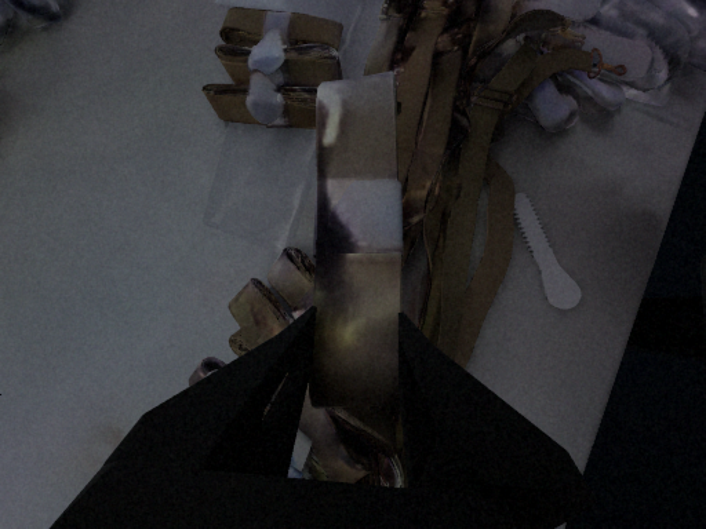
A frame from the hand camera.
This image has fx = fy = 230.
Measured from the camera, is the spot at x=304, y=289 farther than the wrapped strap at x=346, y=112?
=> Yes.
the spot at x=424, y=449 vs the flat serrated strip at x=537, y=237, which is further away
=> Farther: the flat serrated strip at x=537, y=237
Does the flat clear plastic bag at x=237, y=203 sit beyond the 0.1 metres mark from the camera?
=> Yes.
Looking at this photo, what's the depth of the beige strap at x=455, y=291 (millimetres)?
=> It's 300 millimetres away.
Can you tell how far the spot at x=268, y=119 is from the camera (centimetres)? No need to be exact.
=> Around 31 centimetres.
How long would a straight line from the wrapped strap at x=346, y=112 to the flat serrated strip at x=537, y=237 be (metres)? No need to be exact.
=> Just about 0.34 metres.
